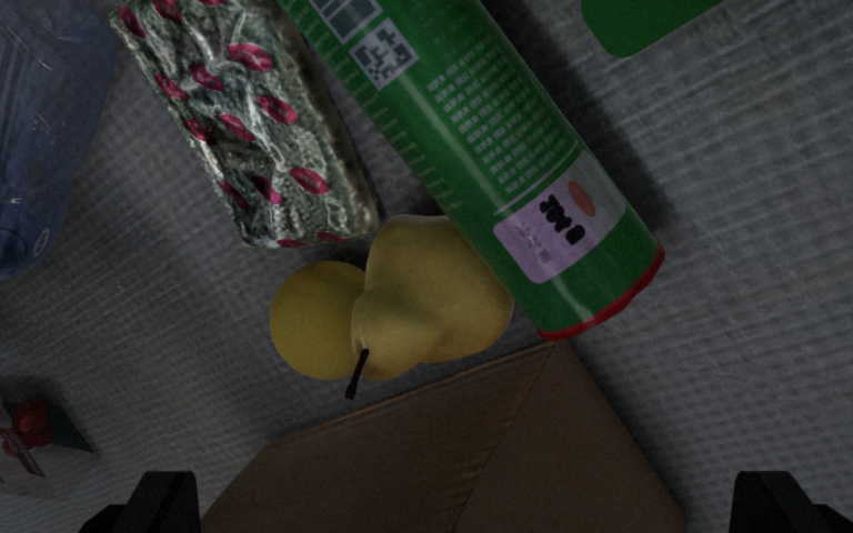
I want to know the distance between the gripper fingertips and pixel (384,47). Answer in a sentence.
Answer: The gap is 22.2 cm.
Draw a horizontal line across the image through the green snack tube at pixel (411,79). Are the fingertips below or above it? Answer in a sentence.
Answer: The fingertips appear below the green snack tube at pixel (411,79) in the image.
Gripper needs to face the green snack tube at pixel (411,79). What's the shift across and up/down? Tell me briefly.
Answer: 1.2 cm left and 4.8 cm up.
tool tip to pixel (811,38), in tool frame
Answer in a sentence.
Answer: You'd move 13.6 cm right, 6.3 cm up and 20.6 cm forward.
